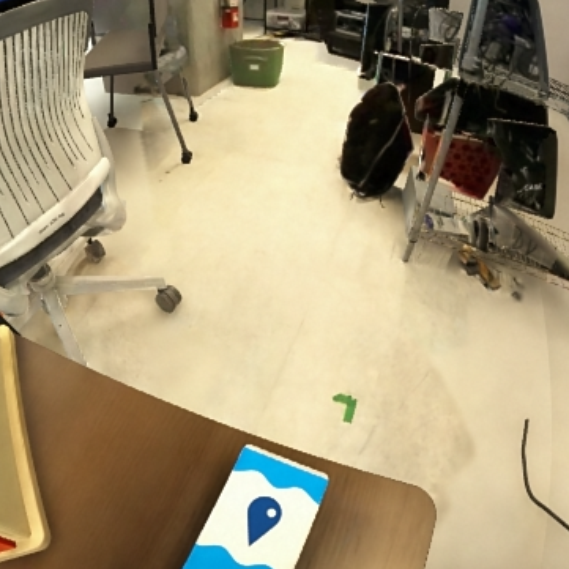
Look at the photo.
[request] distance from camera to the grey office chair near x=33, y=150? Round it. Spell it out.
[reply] sixty centimetres
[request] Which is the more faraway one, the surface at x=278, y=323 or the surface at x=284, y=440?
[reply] the surface at x=278, y=323
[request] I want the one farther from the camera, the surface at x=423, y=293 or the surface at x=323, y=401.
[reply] the surface at x=423, y=293
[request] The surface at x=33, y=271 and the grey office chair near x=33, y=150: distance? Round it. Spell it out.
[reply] twenty-four centimetres
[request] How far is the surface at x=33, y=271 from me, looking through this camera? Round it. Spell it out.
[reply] sixty-eight centimetres
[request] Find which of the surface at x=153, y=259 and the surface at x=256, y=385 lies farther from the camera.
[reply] the surface at x=153, y=259
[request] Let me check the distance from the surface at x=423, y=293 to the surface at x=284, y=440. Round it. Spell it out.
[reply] sixty-eight centimetres
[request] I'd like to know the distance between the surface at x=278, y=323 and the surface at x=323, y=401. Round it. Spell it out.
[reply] twenty-seven centimetres
